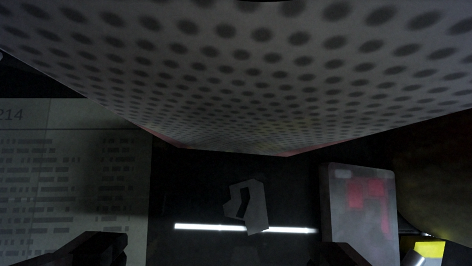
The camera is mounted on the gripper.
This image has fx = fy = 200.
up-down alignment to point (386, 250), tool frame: Down by 1.9 cm
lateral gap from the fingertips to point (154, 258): Left by 4.2 cm
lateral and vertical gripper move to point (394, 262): Right by 10.0 cm, then down by 2.6 cm
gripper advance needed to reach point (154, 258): 4.4 cm
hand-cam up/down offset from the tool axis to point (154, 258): Down by 2.9 cm
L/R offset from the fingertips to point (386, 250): Right by 9.6 cm
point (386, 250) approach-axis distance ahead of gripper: 3.2 cm
